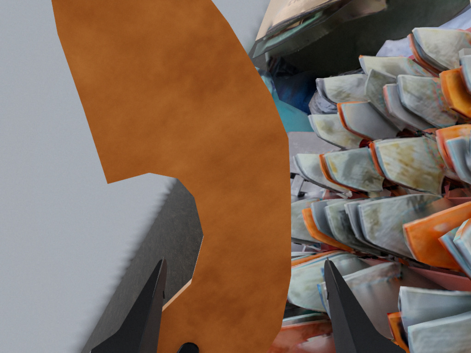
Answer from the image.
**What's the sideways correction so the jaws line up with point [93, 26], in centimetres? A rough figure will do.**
Approximately 5 cm to the left.

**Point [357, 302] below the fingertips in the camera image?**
Yes.

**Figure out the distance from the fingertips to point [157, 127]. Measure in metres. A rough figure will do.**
About 0.06 m straight-line.

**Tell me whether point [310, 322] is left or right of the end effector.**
Confirmed: right.

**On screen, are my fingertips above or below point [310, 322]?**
The fingertips appear above point [310, 322] in the image.

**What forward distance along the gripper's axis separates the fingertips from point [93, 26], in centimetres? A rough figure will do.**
Looks like 4 cm.

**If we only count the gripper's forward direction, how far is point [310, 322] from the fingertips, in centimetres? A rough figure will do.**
Approx. 9 cm.

